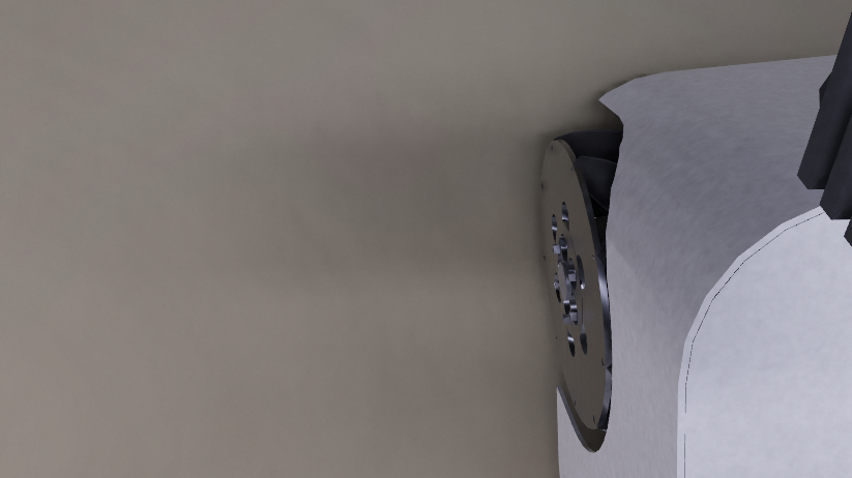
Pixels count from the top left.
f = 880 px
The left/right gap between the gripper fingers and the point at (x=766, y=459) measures 18.7 centimeters right.
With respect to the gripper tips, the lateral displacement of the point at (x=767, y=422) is 18.5 centimeters right.
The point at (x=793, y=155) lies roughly 38.5 centimeters from the fingertips.
